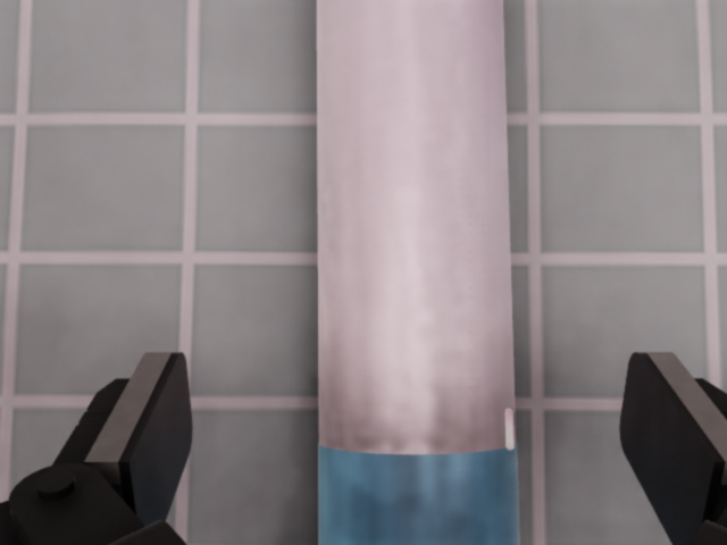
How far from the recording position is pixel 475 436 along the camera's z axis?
0.525ft

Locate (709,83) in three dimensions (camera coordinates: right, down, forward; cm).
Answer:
(9.5, -5.2, 21.1)

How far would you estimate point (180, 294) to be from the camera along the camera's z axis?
8.17 inches

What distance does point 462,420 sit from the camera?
6.27 inches

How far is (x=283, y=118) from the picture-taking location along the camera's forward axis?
21.2 centimetres

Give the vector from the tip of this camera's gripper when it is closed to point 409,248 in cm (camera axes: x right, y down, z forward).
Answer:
(0.1, -2.7, 0.5)

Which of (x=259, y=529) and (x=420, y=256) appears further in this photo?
(x=259, y=529)

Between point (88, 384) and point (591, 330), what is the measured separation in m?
0.135

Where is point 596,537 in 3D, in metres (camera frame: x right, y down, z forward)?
(0.061, 0.069, 0.200)

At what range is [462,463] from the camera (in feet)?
0.518

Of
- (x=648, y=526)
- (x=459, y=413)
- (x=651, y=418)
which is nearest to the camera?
(x=651, y=418)

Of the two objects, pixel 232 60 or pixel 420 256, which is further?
pixel 232 60

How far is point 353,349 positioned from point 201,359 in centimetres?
5.9

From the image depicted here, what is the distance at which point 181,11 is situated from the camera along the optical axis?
0.215m

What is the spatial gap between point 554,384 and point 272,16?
127 mm

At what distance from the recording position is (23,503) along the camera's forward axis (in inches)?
4.00

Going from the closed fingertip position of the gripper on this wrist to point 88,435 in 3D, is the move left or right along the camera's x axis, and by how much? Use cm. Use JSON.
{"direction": "left", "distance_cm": 5.3}

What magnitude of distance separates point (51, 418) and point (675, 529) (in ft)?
0.512

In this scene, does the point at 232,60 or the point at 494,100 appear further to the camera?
the point at 232,60

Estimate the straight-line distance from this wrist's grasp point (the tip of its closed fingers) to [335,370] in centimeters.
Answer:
1.9

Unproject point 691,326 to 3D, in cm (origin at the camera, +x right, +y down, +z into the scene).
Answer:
(8.7, 1.4, 20.4)

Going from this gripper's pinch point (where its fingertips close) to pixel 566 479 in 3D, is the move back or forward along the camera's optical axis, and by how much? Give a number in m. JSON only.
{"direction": "forward", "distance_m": 0.045}

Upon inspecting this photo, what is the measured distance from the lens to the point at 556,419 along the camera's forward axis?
20.3cm

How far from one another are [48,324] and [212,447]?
2.20 inches

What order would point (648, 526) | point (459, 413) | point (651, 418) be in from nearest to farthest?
point (651, 418), point (459, 413), point (648, 526)

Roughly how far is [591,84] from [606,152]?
0.019m

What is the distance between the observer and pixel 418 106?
164 mm
